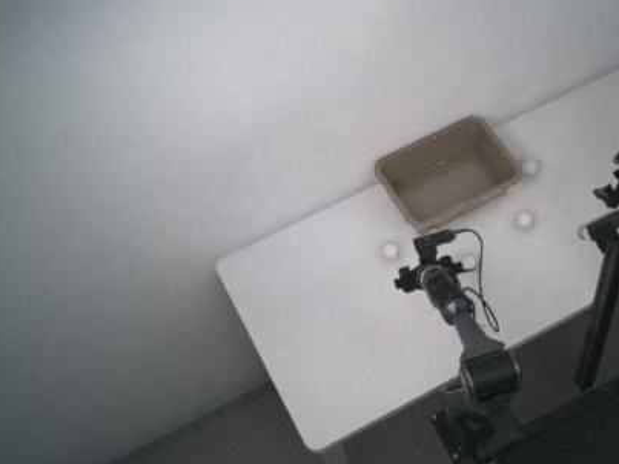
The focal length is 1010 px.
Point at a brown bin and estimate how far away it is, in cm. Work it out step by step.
Position in the image: (417, 171)
Edge pixels: (393, 201), (503, 146)
Span in the image = sqrt((503 - 393)**2 + (201 - 146)**2) = 123 px
Actual span ~ 30.5 cm
Distance = focal length * actual span / span in the image = 1010 * 30.5 / 123 = 250.4 cm
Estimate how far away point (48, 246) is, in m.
2.074
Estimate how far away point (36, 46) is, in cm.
168.7
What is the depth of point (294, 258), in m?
2.402
